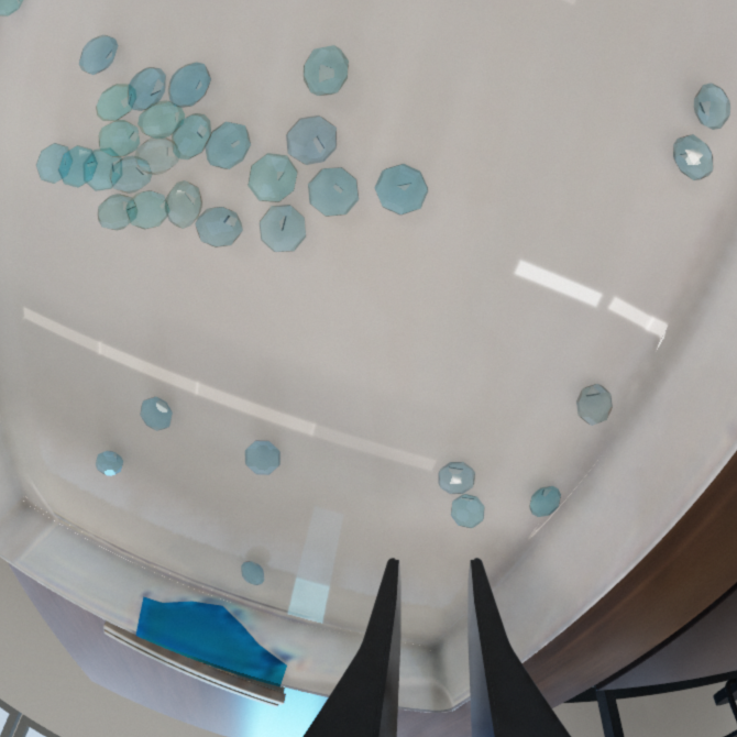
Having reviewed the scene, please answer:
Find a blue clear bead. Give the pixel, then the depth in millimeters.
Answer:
[330, 61], 71 millimeters

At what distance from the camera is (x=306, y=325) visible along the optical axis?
0.364 feet

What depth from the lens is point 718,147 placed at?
0.237 ft

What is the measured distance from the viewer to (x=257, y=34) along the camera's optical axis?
0.08 meters

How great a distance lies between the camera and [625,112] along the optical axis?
0.07 metres

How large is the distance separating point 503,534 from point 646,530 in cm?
5.4

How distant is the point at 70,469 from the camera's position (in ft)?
0.53

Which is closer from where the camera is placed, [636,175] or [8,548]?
[636,175]

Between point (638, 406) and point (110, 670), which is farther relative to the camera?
point (110, 670)

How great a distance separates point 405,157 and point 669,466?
0.329 ft

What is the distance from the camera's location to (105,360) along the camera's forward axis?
127 mm

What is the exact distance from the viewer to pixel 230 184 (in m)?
0.10

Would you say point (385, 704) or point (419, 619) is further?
point (419, 619)

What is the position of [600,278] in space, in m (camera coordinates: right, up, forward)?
(0.055, 0.021, 0.094)

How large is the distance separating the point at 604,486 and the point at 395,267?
88 millimetres

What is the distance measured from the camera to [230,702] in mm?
319

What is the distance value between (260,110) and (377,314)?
0.06m

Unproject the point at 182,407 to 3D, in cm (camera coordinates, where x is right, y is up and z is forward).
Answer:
(-5.8, -1.3, 13.1)
